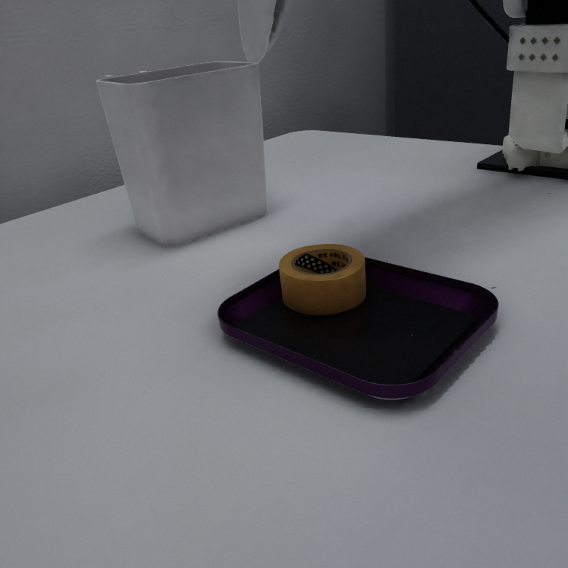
3D distance between the yellow tape at column 322, row 272 and the white container at column 179, row 135 (inches): 5.0
distance camera to the surface at column 272, row 52 (inches): 27.2
point-to-point distance the surface at column 288, row 491–the shallow rectangular container at column 370, row 358 (inches): 2.8
the shallow rectangular container at column 370, row 358 depth (from camera) (inches): 8.8
the white container at column 179, row 135 depth (inches): 13.2
distance camera to the surface at column 415, row 446 (inches): 7.2
depth at the yellow tape at column 322, row 272 (inches): 11.1
the surface at column 520, row 370 z distance from camera (inches): 8.4
